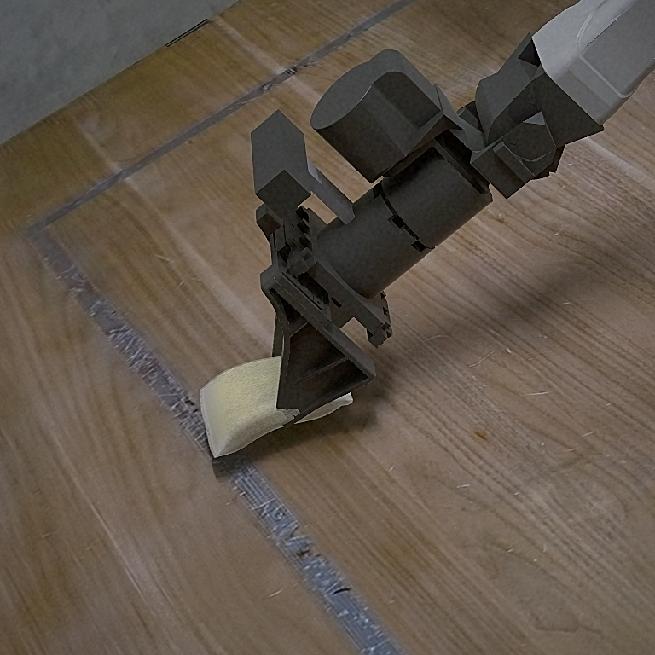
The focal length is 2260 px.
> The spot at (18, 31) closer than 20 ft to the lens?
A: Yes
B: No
A
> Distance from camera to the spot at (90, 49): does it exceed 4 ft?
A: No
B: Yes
B
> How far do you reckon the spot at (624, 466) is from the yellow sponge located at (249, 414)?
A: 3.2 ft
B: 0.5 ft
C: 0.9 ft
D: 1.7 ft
C
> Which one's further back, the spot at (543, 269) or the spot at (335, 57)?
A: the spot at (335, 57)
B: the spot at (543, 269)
A
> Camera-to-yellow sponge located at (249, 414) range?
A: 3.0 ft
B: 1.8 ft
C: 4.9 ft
C
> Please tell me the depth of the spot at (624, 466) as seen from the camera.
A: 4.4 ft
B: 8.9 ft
A
